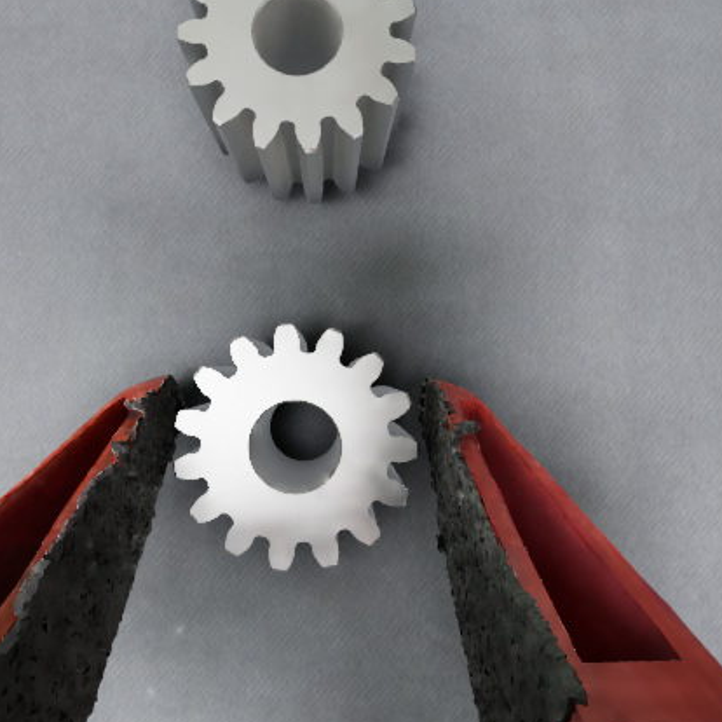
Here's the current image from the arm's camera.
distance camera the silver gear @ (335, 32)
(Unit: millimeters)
around 80 mm
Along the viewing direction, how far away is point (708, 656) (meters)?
around 0.039 m
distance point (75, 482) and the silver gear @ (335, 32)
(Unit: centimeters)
around 8.9 cm
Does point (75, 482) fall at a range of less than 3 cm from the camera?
no
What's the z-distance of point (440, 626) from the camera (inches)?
around 4.0 in
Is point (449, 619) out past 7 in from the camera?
no
